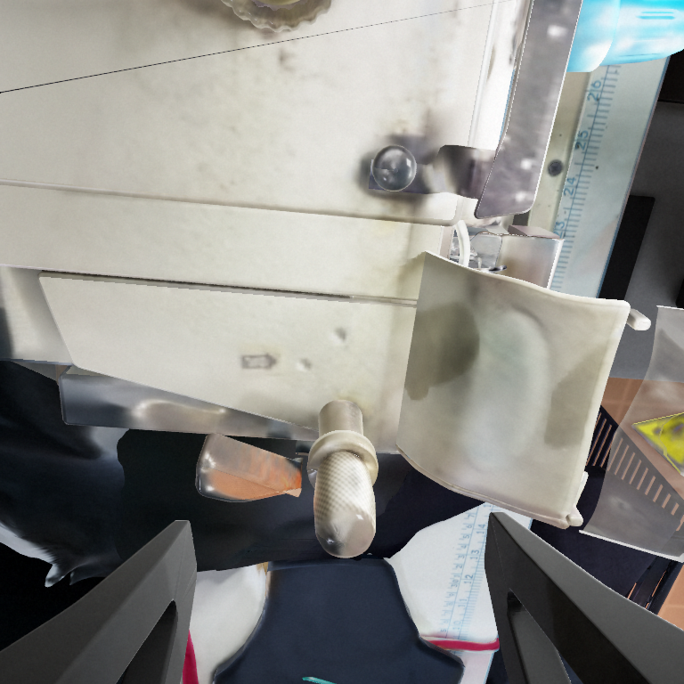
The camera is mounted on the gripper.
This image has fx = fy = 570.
Can you tell how much farther the camera is from the red strip at (451, 643) than from pixel (21, 76)?
approximately 363 millimetres
Please identify which of pixel (558, 77) and pixel (341, 240) is nearest the camera.
pixel (558, 77)
Can you see whether pixel (63, 660) or pixel (569, 303) is farther from the camera?
pixel (569, 303)
Need the closer of pixel (106, 387) and pixel (298, 23) to the camera.
pixel (298, 23)
Can you estimate how far pixel (106, 387) is from the red strip at (451, 643)?
approximately 435 millimetres
